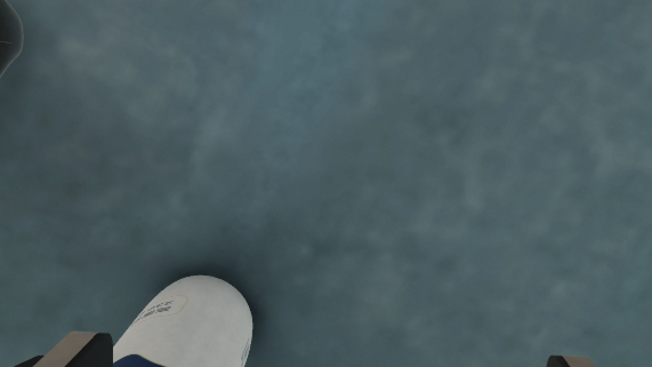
the point at (53, 144) depth value ... 0.332 m
d(the point at (312, 232), the point at (113, 78)) ... 0.113 m
the point at (577, 20) observed depth ... 0.319 m
depth to the point at (346, 231) ... 0.335 m
lens-to-point at (330, 71) distance ... 0.325 m
distance from the point at (577, 20) to the point at (346, 231) ... 0.143 m
real distance the point at (330, 71) to the point at (53, 144) ... 0.130 m
